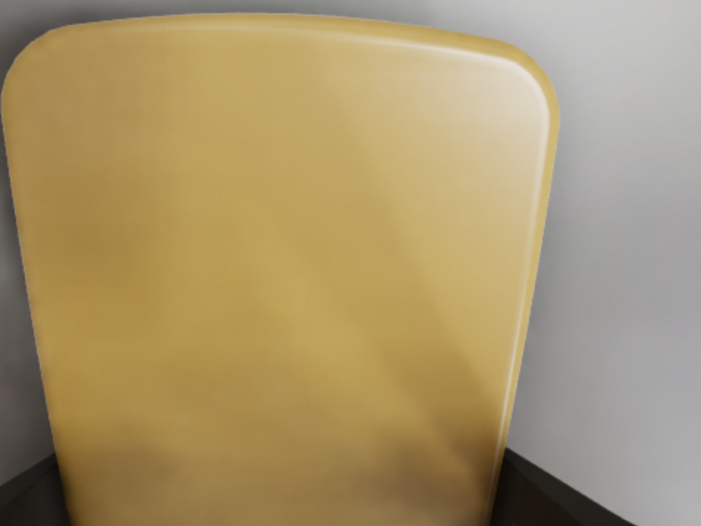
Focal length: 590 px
which is deeper the spot at pixel (227, 285) or the spot at pixel (682, 122) Answer: Given the spot at pixel (227, 285) and the spot at pixel (682, 122), the farther one from the lens is the spot at pixel (682, 122).
Quick one: the spot at pixel (96, 309) or the spot at pixel (19, 347), which is farther out from the camera? Answer: In this photo, of the spot at pixel (19, 347) and the spot at pixel (96, 309), the more distant one is the spot at pixel (19, 347).
What is the depth value of the spot at pixel (587, 87)? Answer: The depth of the spot at pixel (587, 87) is 106 mm.
Guess how far the spot at pixel (41, 495) is from the lens. Answer: The distance between the camera and the spot at pixel (41, 495) comes out to 88 mm.
